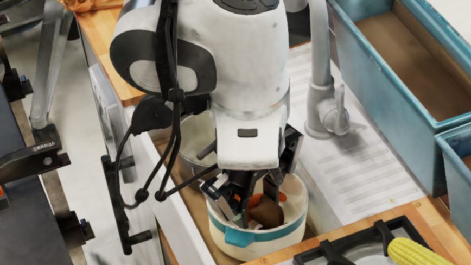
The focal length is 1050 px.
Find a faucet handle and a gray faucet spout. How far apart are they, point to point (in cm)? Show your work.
Faucet handle: at (333, 111), depth ≈ 124.2 cm
Gray faucet spout: at (324, 63), depth ≈ 123.0 cm
Difference across the image ≈ 5.6 cm
Depth difference = 124.2 - 123.0 = 1.2 cm
Distance = √(difference across the image² + depth difference²) = √(5.6² + 1.2²) = 5.7 cm
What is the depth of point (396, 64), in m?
1.193
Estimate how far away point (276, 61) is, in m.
1.045
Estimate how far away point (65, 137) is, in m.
2.190
